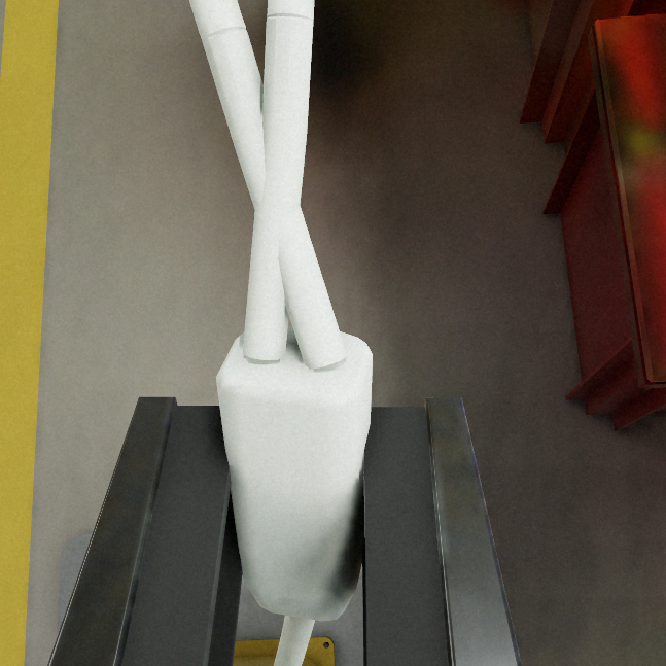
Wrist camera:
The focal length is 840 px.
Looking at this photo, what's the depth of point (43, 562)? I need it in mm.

1042 mm

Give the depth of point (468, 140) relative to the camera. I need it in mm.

1132 mm

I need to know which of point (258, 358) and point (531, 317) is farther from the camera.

point (531, 317)

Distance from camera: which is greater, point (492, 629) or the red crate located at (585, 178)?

the red crate located at (585, 178)

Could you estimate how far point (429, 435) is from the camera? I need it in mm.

98 mm

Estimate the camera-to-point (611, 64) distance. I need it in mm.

749 mm

